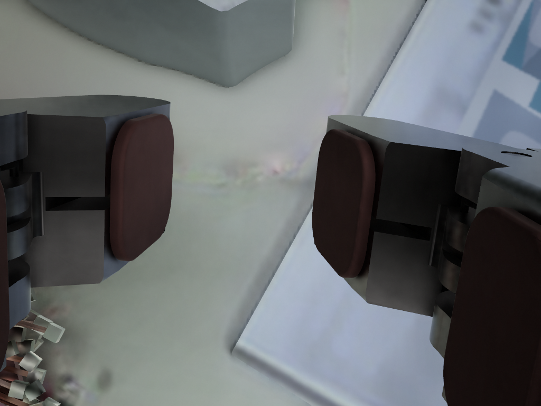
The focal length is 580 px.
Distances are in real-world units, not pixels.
The distance from pixel (449, 71) to pixel (394, 331) is 12.6 cm.
Pixel (138, 158) appears at a camera distance of 11.8 cm.
The camera's distance to pixel (394, 331) comes out to 26.5 cm.
Measured in 3D, the distance from pixel (2, 394) to pixel (398, 206) is 20.7 cm.
Pixel (2, 394) sits deeper in the scene than pixel (398, 206), by 13.3 cm.
From the lens, pixel (449, 71) is about 27.7 cm away.
The estimated distance from pixel (138, 158) to pixel (259, 36) is 15.0 cm.
